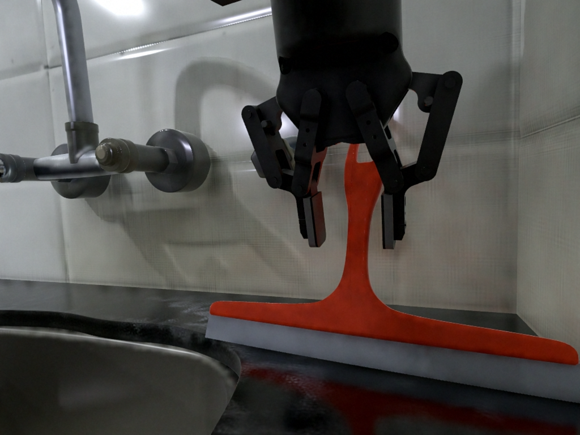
### I want to know how far the grey wall tap located at x=72, y=169 is from the camera. Report lengths in cm. Answer in JSON.
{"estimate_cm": 34.0}

### I want to know how far the orange squeegee located at x=400, y=339 is from the camera. Report lengths in cm. Answer in JSON.
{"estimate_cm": 20.6}

### I want to know how far the point at x=409, y=271 is from the camera. Report lengths in cm. Answer in JSON.
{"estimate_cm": 31.4}

